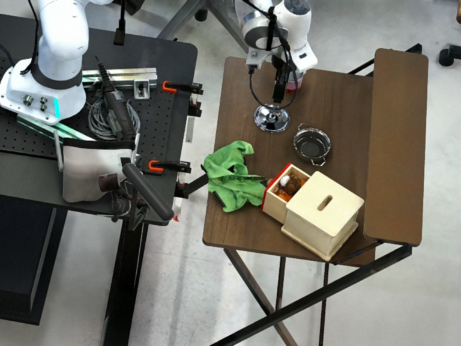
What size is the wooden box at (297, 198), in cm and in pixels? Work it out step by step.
Physical span ≈ 25.6 cm
Edge pixels: (268, 180), (351, 234)
Span in the image = √((351 - 268)² + (234 - 180)²) = 99 px
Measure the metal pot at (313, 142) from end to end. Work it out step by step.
Physical span ≈ 9.8 cm
Edge pixels: (294, 138), (328, 150)
Span in the image = √((328 - 294)² + (150 - 138)²) = 36 px
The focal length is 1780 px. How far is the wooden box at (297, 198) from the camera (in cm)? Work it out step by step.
Depth = focal length · physical span / span in the image = 1780 · 25.6 / 99 = 460.3 cm
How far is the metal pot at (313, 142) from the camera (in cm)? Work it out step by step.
Depth = focal length · physical span / span in the image = 1780 · 9.8 / 36 = 484.6 cm
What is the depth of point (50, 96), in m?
4.525
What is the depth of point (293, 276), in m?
5.384
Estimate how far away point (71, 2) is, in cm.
432.1
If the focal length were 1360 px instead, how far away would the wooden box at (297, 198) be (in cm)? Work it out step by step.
Depth = focal length · physical span / span in the image = 1360 · 25.6 / 99 = 351.7 cm
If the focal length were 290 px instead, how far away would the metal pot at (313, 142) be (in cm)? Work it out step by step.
Depth = focal length · physical span / span in the image = 290 · 9.8 / 36 = 78.9 cm
